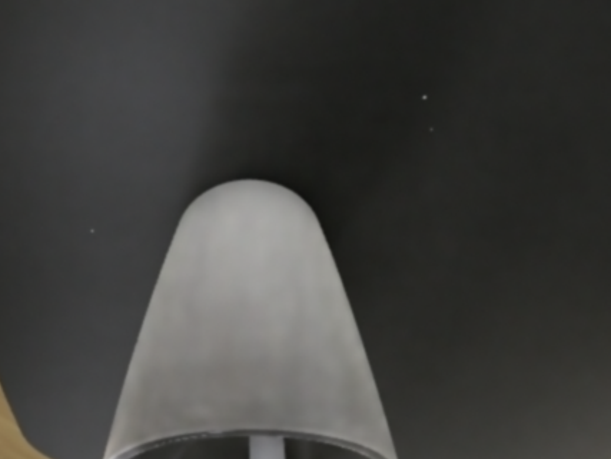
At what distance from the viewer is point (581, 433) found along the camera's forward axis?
378mm

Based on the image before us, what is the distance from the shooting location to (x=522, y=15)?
6.44 inches

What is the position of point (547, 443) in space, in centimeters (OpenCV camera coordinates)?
(25.5, 20.5, 37.7)

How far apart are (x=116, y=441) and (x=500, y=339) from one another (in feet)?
0.828

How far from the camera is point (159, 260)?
0.697 feet

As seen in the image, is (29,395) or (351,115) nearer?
(351,115)

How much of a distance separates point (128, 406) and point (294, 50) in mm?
138

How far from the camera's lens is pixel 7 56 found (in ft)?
0.484

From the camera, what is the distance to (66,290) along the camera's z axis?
21.5cm

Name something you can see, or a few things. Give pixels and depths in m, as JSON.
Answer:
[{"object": "white cup", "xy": [219, 306], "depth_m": 0.117}]

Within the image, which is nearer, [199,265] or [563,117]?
[199,265]

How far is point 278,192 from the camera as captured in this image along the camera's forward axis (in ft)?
0.615

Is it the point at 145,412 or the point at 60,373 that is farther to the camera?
the point at 60,373

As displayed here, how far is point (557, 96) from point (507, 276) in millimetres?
106

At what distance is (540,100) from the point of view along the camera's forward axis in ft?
0.609

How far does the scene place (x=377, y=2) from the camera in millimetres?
159

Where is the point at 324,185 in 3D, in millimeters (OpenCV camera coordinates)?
(8, -20, 200)

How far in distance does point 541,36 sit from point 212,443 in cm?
22.0
